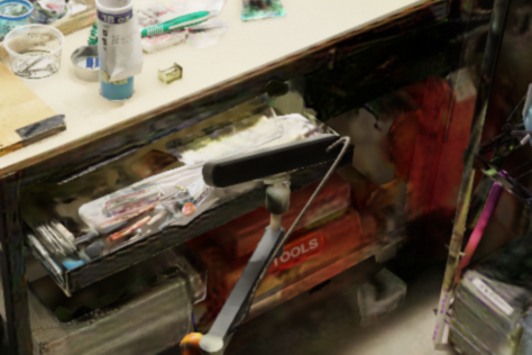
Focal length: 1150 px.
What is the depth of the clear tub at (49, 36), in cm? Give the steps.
Physical span ≈ 10.2 cm
Edge pixels: (8, 52), (61, 52)
Span in pixels = 61 − 8 = 53 px
Depth = focal length × physical span ÷ span in pixels = 1150 × 10.2 ÷ 53 = 221.3 cm
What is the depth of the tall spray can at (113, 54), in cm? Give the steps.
Physical span ≈ 8.2 cm
Edge pixels: (98, 55), (142, 53)
Span in pixels = √((142 − 98)² + (55 − 53)²) = 44 px
Depth = focal length × physical span ÷ span in pixels = 1150 × 8.2 ÷ 44 = 214.3 cm
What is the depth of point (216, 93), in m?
2.26
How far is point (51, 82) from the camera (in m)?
2.22
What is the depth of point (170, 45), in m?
2.32
